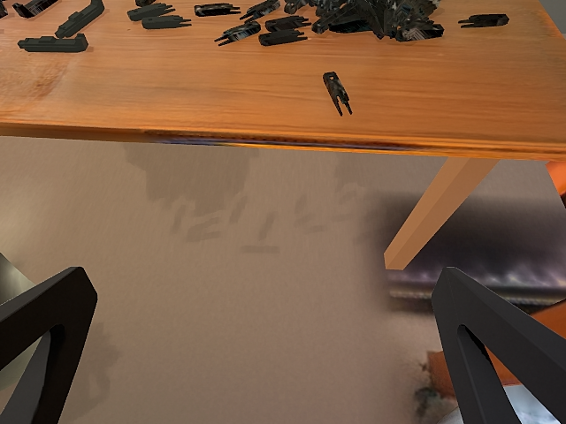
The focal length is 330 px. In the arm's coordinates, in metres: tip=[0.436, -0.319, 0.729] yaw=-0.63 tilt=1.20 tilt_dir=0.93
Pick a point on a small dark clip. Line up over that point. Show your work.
Small dark clip: at (245, 33)
Spot straight below the gripper: (277, 392)
Offset right in the image: about -0.037 m
Offset up in the image: about 0.351 m
Image right, in the arm's axes = (cos(yaw), sin(yaw)) = (cos(-0.63), sin(-0.63)) = (0.808, -0.589)
Image up, in the arm's axes = (-sin(yaw), cos(yaw)) = (0.589, 0.808)
Move = offset right * image right + offset up * image up = -0.037 * (0.808, -0.589) + 0.351 * (0.589, 0.808) = (0.177, 0.305) m
Goal = tip + move = (0.436, -0.319) + (0.177, 0.305) = (0.613, -0.014) m
Distance to move = sqrt(0.177^2 + 0.305^2) = 0.353 m
Lined up before moving (within 0.02 m)? 0.353 >= 0.02, so no
